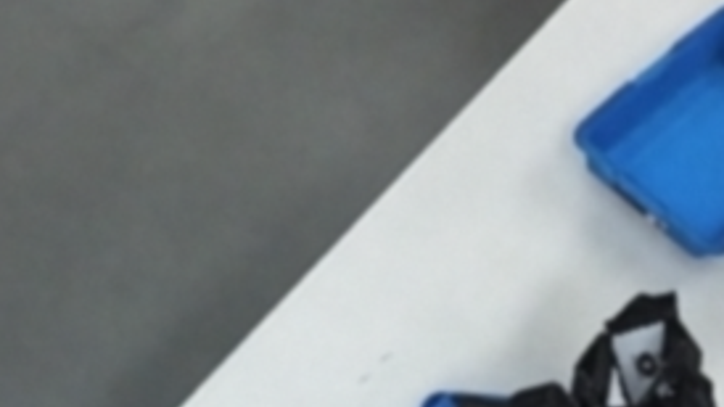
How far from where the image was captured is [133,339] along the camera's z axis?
6.583ft

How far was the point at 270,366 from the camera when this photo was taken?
3.792 feet

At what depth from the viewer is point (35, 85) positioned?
2.338 m

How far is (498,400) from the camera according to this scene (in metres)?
1.035

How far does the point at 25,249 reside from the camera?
83.32 inches

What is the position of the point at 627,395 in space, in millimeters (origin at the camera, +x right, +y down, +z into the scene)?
(237, 170, 880)

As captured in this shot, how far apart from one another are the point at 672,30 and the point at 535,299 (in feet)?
1.532

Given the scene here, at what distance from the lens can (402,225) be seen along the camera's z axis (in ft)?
4.100

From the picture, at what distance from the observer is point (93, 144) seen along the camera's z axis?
2253 mm

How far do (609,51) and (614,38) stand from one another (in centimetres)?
2.5

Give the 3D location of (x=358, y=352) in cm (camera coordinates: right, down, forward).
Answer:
(-0.4, 17.4, 116.3)

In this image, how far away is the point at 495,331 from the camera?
1174mm

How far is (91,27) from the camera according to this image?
2425mm

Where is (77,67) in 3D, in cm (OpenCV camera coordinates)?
(-64.4, -30.5, 236.4)
